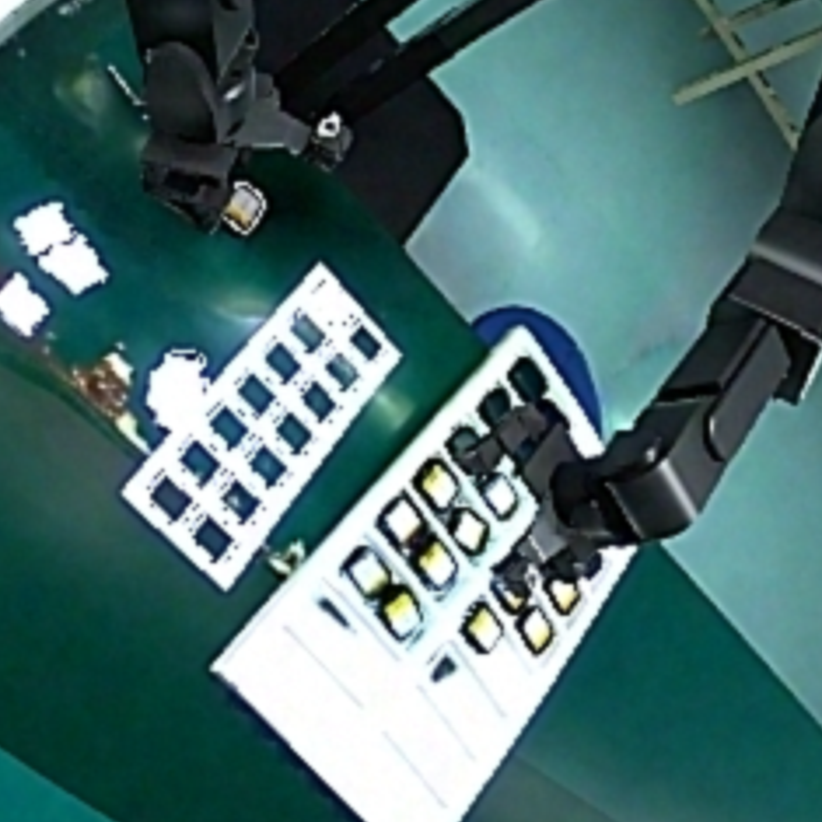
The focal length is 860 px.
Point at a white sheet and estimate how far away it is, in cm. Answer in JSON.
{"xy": [334, 309], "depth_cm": 77.8}
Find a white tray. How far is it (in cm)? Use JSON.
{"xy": [438, 729], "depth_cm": 76.6}
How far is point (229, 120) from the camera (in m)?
0.547
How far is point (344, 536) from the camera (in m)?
0.723
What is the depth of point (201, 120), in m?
0.530
